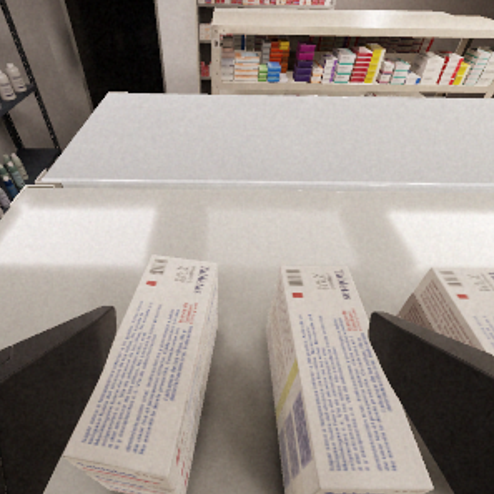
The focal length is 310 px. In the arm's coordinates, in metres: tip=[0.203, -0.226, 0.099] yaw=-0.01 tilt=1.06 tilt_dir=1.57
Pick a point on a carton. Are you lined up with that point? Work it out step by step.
Carton: at (108, 478)
Spot straight below the gripper: (230, 432)
Error right in the image ≈ -0.057 m
Error up in the image ≈ -0.031 m
Image right, in the arm's axes = (cos(yaw), sin(yaw)) = (cos(-0.01), sin(-0.01)) = (1.000, -0.010)
Image up, in the arm's axes = (-sin(yaw), cos(yaw)) = (0.010, 1.000)
Move = error right × image right + error up × image up = -0.057 × (1.000, -0.010) + (-0.031) × (0.010, 1.000) = (-0.057, -0.030) m
Target = tip + move = (0.203, -0.226) + (-0.057, -0.030) = (0.146, -0.256) m
Length of the move = √((-0.057)² + (-0.030)²) = 0.064 m
Lined up (within 0.02 m)? 0.064 ≥ 0.02, so no
